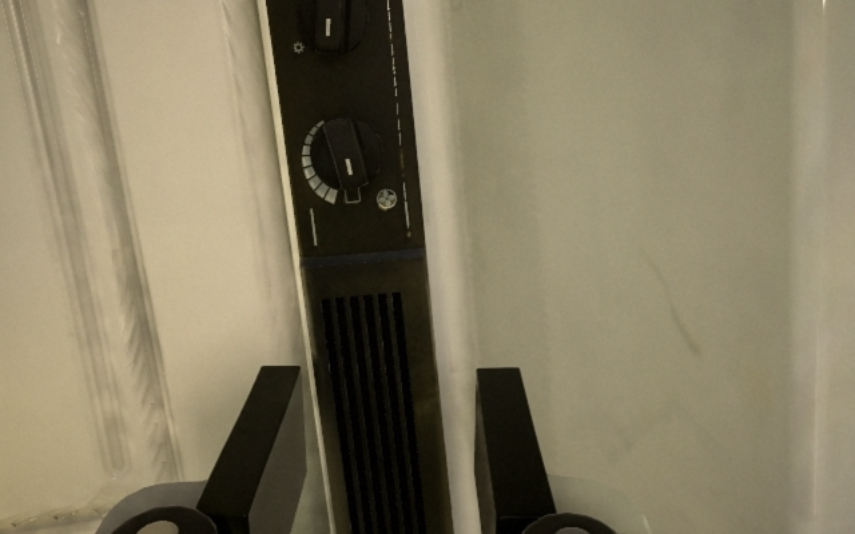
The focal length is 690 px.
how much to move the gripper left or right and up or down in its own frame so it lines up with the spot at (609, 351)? right: 60 mm and down: 25 mm
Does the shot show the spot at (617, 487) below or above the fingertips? below
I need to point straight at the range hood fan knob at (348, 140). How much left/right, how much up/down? left: 23 mm and up: 24 mm
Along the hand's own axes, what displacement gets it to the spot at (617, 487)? right: 64 mm, down: 68 mm and forward: 71 mm
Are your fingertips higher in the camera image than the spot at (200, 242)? no
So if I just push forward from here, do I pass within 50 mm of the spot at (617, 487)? no
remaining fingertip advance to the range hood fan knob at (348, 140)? 154 mm
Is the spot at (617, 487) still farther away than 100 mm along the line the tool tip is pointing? no
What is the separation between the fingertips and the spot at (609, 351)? 101 mm
